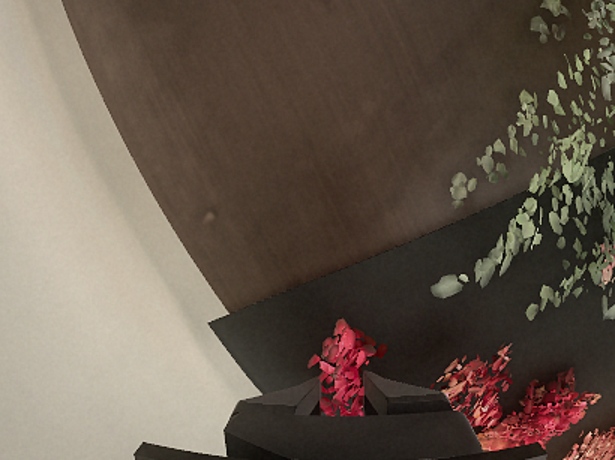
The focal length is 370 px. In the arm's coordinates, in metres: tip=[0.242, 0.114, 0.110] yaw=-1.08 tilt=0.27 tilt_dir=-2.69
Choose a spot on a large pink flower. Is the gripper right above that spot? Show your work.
Large pink flower: at (593, 453)
Going straight down, the gripper lands at: (342, 347)
Offset right in the picture ≈ 0.210 m
Offset up in the picture ≈ -0.128 m
Picture right, in the arm's axes = (cos(yaw), sin(yaw)) = (cos(-1.08), sin(-1.08)) = (0.471, -0.882)
Picture up, in the arm's axes = (-sin(yaw), cos(yaw)) = (0.882, 0.471)
Move = offset right · picture right + offset up · picture up = 0.210 · (0.471, -0.882) + (-0.128) · (0.882, 0.471) = (-0.014, -0.246) m
Target = tip + move = (0.242, 0.114) + (-0.014, -0.246) = (0.228, -0.132) m
Length of the move = √((-0.014)² + (-0.246)²) = 0.246 m
Lined up (within 0.02 m)? 0.246 ≥ 0.02, so no
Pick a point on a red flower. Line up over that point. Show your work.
Red flower: at (525, 436)
Going straight down, the gripper lands at: (342, 347)
Offset right in the picture ≈ 0.119 m
Offset up in the picture ≈ -0.065 m
Picture right, in the arm's axes = (cos(yaw), sin(yaw)) = (cos(-1.08), sin(-1.08)) = (0.471, -0.882)
Picture up, in the arm's axes = (-sin(yaw), cos(yaw)) = (0.882, 0.471)
Move = offset right · picture right + offset up · picture up = 0.119 · (0.471, -0.882) + (-0.065) · (0.882, 0.471) = (-0.001, -0.136) m
Target = tip + move = (0.242, 0.114) + (-0.001, -0.136) = (0.241, -0.022) m
Length of the move = √((-0.001)² + (-0.136)²) = 0.136 m
Already lined up (within 0.02 m)? 0.136 ≥ 0.02, so no
